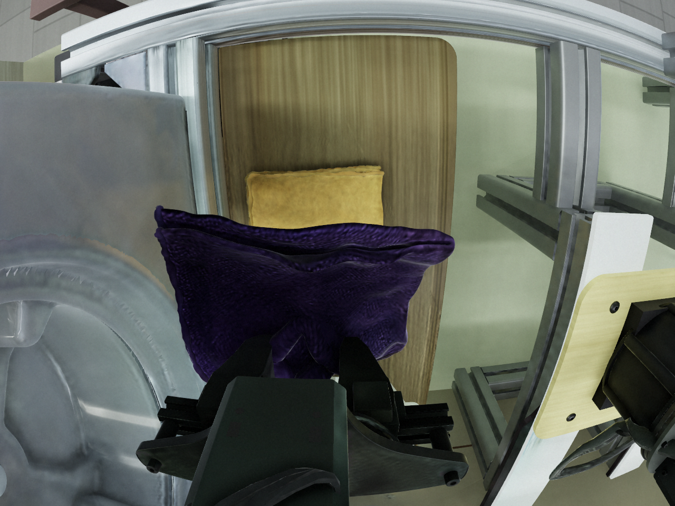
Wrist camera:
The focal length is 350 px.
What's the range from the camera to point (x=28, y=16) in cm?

83.2 centimetres

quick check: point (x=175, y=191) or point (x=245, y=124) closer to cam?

point (x=175, y=191)

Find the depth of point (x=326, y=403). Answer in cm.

6.9 centimetres

